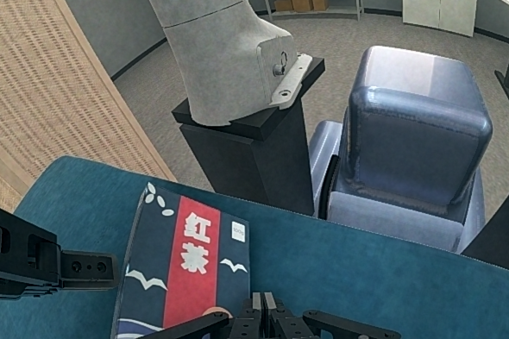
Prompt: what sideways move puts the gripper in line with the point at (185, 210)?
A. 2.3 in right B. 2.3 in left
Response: B

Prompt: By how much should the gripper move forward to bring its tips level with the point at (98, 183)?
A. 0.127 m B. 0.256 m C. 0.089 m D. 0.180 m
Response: D

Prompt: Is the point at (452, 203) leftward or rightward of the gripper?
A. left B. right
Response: B

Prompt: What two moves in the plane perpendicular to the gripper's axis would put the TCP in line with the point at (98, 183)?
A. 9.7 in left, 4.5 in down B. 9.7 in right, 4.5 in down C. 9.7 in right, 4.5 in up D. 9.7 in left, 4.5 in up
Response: D

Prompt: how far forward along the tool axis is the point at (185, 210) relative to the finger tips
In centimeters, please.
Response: 1.5 cm

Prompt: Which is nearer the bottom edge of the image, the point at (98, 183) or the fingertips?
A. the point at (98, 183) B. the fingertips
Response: B

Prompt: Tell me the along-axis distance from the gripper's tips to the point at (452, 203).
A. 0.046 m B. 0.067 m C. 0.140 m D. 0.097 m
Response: C

